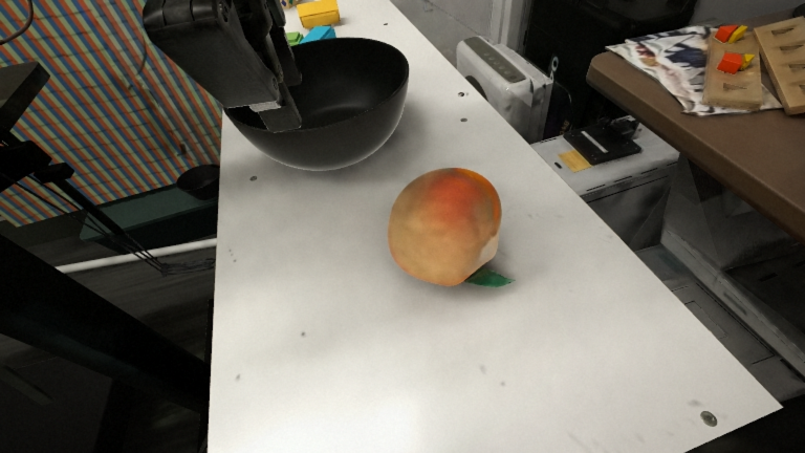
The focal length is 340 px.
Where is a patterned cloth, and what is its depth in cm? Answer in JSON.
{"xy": [682, 52], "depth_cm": 54.9}
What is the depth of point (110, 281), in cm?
134.0
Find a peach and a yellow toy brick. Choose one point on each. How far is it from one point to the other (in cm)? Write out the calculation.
Peach: at (440, 220), depth ≈ 19.1 cm
Yellow toy brick: at (318, 18), depth ≈ 55.6 cm
Gap in the image plane ≈ 36.9 cm
Depth gap = 55.6 − 19.1 = 36.5 cm
Distance = √(gap in the image plane² + depth gap²) = √(36.9² + 36.5²) = 51.9 cm
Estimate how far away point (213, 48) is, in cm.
13.0
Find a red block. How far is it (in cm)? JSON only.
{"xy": [725, 65], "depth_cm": 48.1}
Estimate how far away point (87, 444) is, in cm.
79.5
